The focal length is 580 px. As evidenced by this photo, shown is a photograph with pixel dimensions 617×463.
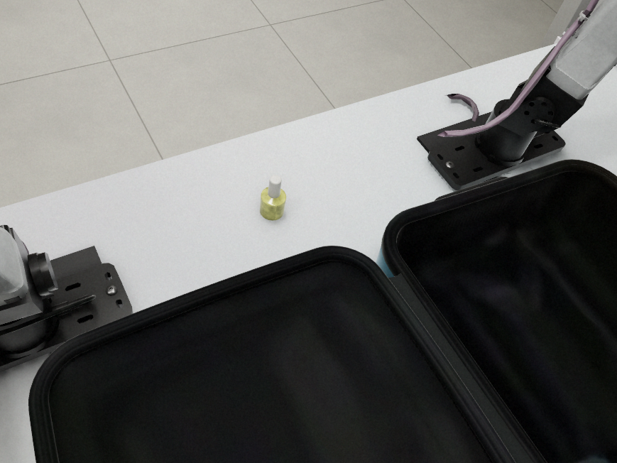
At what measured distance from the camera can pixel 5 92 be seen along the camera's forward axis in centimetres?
178.4

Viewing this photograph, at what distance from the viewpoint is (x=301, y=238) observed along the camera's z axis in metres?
0.671

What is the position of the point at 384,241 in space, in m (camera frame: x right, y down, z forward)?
(0.075, 0.010, 0.571)

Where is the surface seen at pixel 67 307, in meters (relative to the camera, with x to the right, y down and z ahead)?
(-0.215, 0.068, 0.511)

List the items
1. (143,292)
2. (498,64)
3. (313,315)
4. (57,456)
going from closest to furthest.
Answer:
(57,456), (313,315), (143,292), (498,64)

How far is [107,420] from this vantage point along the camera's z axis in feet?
1.424

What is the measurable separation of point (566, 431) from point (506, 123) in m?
0.358

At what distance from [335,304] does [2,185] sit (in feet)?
4.525

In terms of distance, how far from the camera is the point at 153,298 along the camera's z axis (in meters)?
0.603

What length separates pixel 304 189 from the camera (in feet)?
2.348

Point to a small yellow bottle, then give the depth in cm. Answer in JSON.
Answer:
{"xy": [277, 209], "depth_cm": 66.5}

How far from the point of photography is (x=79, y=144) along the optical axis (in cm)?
170.0

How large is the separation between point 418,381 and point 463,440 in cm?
5.7

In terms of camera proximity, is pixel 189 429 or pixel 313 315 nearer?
pixel 189 429

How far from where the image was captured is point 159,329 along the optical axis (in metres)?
0.484

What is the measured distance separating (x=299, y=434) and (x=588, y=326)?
374 millimetres

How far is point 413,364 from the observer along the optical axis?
1.622 feet

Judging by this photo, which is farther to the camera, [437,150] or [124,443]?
[437,150]
